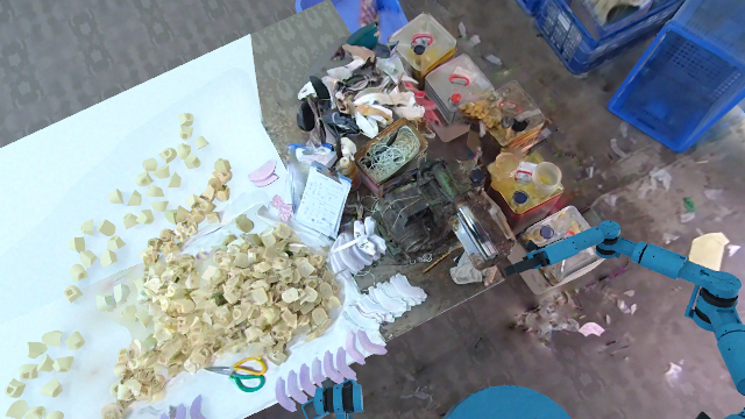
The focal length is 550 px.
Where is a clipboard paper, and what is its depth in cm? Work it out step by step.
Location: (321, 190)
Opposite edges: (303, 193), (344, 205)
Apparent size = sqrt((344 - 303)^2 + (205 - 193)^2) = 43 px
Actual size: about 15.1 cm
Depth = focal length * actual size / apparent size = 550 * 15.1 / 43 = 193.1 cm
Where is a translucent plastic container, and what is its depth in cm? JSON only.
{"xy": [446, 98], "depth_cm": 244.4}
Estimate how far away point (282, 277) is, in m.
1.699
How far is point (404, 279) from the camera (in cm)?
179.5
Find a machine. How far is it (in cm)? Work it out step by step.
Location: (438, 208)
Opposite edges: (386, 248), (484, 202)
Apparent size = sqrt((484 - 386)^2 + (248 - 202)^2) = 108 px
Actual size: about 34.8 cm
Depth = focal length * actual size / apparent size = 550 * 34.8 / 108 = 177.2 cm
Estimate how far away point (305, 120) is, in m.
1.952
